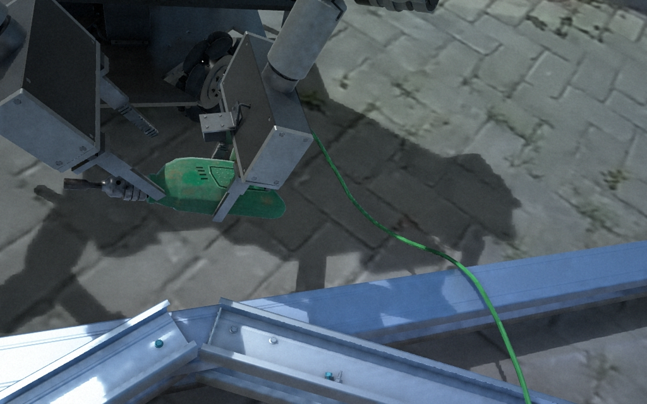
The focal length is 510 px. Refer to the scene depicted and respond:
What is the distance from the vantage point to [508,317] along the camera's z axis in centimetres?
85.1

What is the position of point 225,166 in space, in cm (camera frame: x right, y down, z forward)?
(-11.9, -4.2, 61.1)

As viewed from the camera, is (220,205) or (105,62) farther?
(220,205)

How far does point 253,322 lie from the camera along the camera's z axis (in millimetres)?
663

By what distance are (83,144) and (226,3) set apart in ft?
1.217

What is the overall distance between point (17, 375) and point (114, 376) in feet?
0.338

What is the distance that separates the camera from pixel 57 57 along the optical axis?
0.436 m

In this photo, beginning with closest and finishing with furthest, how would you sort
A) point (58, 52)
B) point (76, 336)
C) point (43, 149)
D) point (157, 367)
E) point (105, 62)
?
1. point (43, 149)
2. point (58, 52)
3. point (105, 62)
4. point (157, 367)
5. point (76, 336)

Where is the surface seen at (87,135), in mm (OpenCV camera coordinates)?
(-197, -56, 422)

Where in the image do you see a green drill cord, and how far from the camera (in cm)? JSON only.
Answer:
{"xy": [513, 356], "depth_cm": 68.1}

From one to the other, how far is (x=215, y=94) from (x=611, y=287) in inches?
30.66

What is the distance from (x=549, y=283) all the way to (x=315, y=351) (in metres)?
0.414

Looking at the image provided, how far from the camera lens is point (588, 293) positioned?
0.846 m

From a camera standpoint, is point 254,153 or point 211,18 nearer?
point 254,153

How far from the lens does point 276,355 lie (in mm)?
643

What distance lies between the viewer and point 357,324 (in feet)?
2.289

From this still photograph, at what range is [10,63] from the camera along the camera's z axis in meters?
0.402

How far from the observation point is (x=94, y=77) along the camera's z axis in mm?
479
